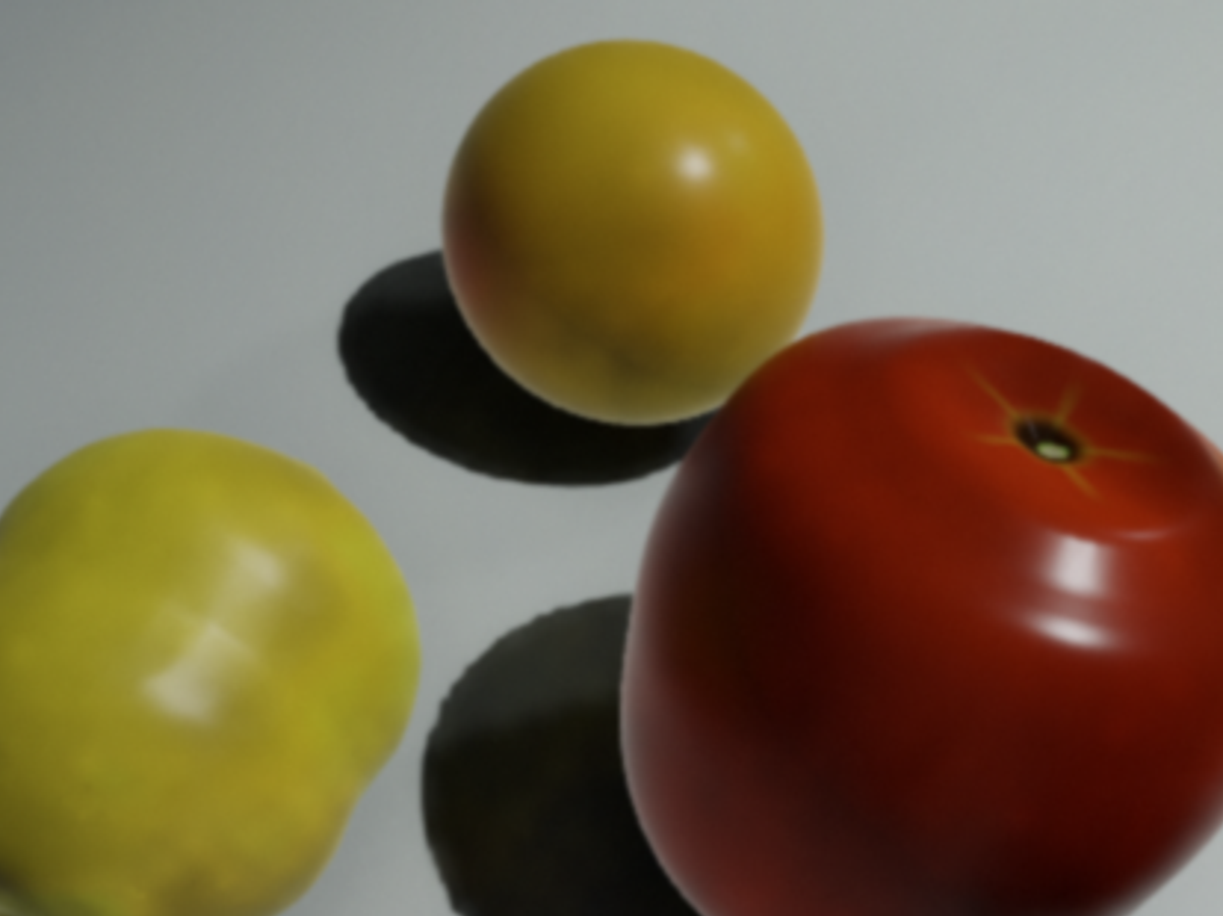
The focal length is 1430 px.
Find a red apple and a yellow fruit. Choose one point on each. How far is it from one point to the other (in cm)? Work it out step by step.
Red apple: pixel (1088, 595), depth: about 13.2 cm
Yellow fruit: pixel (565, 184), depth: about 19.6 cm
Offset in the image plane: about 7.7 cm
Depth offset = 19.6 - 13.2 = 6.4 cm
Distance = sqrt(offset in the image plane^2 + depth offset^2) = sqrt(7.7^2 + 6.4^2) = 10.0 cm
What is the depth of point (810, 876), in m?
0.15
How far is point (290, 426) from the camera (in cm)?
22.1
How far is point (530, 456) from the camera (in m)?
0.23
